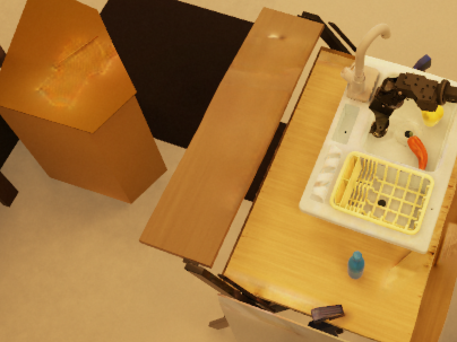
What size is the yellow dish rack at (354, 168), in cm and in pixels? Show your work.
Physical span ≈ 18.3 cm
Edge pixels: (338, 178), (426, 207)
Apparent span = √((426 − 338)² + (207 − 178)²) = 93 px
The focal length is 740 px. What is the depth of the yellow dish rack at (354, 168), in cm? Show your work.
Depth = focal length × physical span ÷ apparent span = 740 × 18.3 ÷ 93 = 145.6 cm
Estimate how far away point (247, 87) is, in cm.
160.7
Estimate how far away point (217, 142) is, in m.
1.541
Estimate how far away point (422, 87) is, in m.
1.340
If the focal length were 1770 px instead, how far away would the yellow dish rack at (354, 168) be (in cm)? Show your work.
Depth = focal length × physical span ÷ apparent span = 1770 × 18.3 ÷ 93 = 348.3 cm
